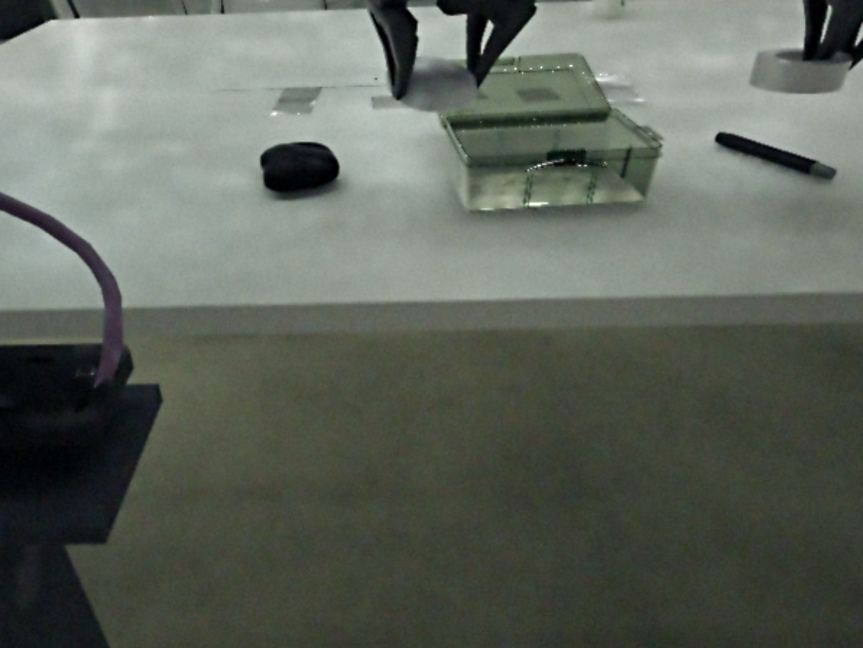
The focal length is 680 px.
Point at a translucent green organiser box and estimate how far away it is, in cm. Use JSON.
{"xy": [560, 112], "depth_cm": 64.2}
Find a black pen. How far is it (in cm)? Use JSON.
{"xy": [776, 159], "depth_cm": 64.3}
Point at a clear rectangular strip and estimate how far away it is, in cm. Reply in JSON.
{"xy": [304, 99], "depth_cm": 87.3}
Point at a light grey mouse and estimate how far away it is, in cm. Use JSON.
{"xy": [443, 74], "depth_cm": 52.9}
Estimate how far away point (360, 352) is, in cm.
174.1
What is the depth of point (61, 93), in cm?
96.3
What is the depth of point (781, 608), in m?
1.113
